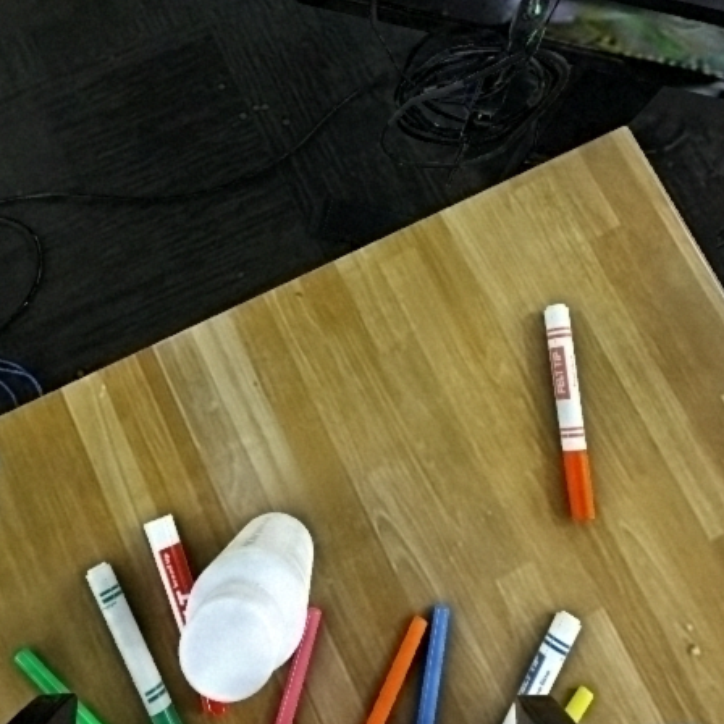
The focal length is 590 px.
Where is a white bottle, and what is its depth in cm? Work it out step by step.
Location: (270, 545)
Opposite edges: (216, 556), (306, 606)
Apparent size = sqrt((306 - 216)**2 + (606 - 556)**2) = 103 px
Actual size ~ 4.4 cm
Distance from the camera = focal length * actual size / apparent size = 590 * 4.4 / 103 = 25.2 cm
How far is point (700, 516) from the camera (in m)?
0.379
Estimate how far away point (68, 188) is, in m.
1.211
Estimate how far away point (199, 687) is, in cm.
19.7
